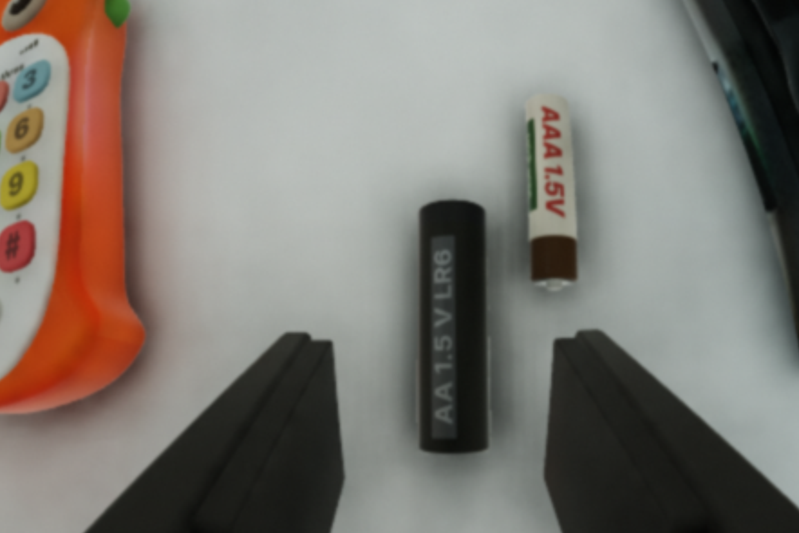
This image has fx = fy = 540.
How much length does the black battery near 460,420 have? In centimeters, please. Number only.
4.8
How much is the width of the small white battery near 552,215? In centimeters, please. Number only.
1.0
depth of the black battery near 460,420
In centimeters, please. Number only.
9.5
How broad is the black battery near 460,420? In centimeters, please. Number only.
1.3
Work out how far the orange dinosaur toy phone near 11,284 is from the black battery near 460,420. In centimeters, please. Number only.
9.8
